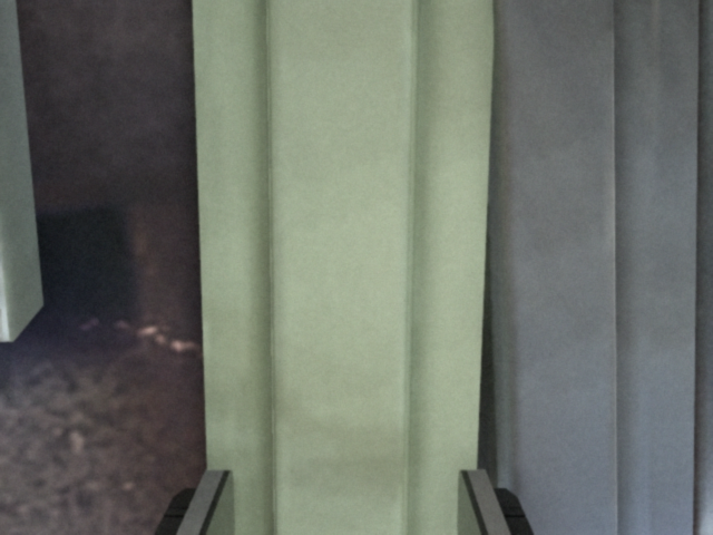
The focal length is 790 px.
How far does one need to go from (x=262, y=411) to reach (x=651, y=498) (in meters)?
0.126

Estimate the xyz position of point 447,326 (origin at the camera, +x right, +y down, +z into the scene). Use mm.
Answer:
(26, 17, 230)

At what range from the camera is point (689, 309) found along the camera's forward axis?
241 millimetres

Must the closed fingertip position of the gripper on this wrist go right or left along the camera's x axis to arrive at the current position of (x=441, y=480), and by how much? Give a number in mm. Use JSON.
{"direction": "right", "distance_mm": 29}

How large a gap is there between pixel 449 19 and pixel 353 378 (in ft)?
0.335

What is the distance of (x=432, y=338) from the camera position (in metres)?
0.230

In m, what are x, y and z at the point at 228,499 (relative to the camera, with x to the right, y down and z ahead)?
(-0.033, 0.061, 0.207)

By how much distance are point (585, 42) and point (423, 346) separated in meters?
0.095

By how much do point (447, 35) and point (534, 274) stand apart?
0.070 metres

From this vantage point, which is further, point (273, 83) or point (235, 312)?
point (235, 312)

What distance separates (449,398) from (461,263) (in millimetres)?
41

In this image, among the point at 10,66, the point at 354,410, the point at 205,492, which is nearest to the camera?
the point at 10,66

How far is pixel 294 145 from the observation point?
0.698 ft

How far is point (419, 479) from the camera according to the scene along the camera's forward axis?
0.239 meters

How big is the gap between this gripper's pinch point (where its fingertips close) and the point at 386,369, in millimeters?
38

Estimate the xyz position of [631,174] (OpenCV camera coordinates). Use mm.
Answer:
(81, -27, 233)

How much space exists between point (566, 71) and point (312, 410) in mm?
117

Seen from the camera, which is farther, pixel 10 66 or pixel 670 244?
pixel 670 244

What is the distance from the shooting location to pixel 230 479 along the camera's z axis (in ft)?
0.684

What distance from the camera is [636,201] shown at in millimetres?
234

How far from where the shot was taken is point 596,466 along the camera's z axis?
0.766ft

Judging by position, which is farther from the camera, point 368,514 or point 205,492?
point 368,514

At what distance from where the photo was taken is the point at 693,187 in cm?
23.4

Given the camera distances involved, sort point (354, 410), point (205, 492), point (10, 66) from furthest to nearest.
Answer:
1. point (354, 410)
2. point (205, 492)
3. point (10, 66)

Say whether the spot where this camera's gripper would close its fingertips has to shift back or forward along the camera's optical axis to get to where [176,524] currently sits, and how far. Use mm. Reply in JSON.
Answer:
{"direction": "back", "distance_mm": 24}

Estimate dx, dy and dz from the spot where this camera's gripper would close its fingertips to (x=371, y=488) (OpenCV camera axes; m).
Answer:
(0.007, 0.001, 0.018)

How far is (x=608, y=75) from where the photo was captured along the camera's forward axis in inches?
8.43
